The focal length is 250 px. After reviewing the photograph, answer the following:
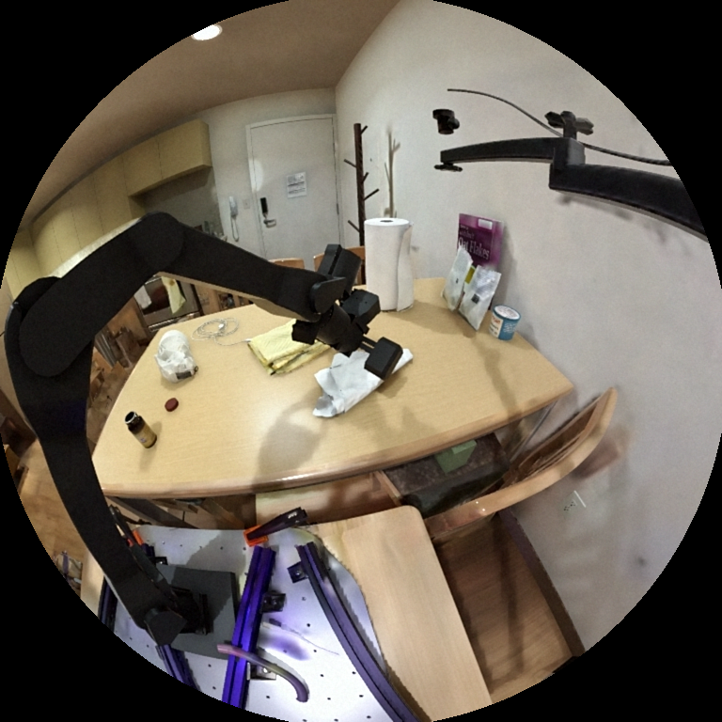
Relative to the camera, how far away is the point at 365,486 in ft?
3.620

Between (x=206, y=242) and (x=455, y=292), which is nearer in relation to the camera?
(x=206, y=242)

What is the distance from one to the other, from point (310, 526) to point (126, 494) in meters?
0.429

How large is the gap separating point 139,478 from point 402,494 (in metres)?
0.670

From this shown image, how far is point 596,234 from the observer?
354 millimetres

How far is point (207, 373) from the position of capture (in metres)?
0.607

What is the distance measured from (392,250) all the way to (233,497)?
1.292m

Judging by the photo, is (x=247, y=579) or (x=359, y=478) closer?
(x=247, y=579)

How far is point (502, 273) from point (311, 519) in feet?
4.098

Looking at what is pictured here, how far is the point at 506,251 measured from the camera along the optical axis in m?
0.675

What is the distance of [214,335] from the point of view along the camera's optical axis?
76.5 centimetres

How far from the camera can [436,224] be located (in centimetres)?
100.6

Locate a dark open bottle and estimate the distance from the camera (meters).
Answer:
(134,424), 0.369 meters

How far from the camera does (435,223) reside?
1.010 meters

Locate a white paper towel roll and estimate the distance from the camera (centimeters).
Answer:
(379, 233), 65.6 centimeters

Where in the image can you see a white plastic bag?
[481,301]

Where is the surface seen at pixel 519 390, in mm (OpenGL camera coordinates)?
(372, -70, -513)

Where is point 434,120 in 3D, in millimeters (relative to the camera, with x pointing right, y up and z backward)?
(318, 1034, -708)

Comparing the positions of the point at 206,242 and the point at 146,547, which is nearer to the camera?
the point at 206,242

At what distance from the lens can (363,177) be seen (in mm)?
1221
